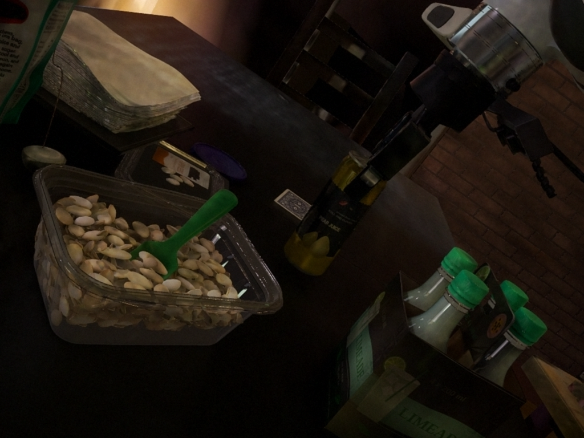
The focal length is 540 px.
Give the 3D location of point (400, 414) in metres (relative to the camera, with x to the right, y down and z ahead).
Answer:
(0.085, 0.154, 0.428)

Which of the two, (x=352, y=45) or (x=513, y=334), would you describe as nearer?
(x=513, y=334)

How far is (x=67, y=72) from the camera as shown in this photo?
56.8 centimetres

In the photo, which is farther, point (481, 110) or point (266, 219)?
point (266, 219)

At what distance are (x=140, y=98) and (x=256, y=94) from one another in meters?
0.802

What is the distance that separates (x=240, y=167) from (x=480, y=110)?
390 mm

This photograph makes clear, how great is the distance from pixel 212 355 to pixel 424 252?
69.8 centimetres

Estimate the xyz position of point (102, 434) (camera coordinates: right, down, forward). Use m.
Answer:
(-0.112, 0.127, 0.321)

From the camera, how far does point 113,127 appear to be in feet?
1.895

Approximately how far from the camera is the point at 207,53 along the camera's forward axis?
1.451 metres

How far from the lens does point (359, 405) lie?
0.431 m

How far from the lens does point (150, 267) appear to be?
0.404 m

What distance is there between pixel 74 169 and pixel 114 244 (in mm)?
68

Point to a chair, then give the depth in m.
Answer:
(341,84), 1.903 m

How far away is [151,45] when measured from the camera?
1170mm

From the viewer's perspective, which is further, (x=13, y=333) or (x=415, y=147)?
(x=415, y=147)

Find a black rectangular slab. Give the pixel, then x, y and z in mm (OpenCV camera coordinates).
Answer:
(69, 120), at (-226, -100, 552)

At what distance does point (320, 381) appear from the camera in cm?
49.6

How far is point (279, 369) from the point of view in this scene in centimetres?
47.5
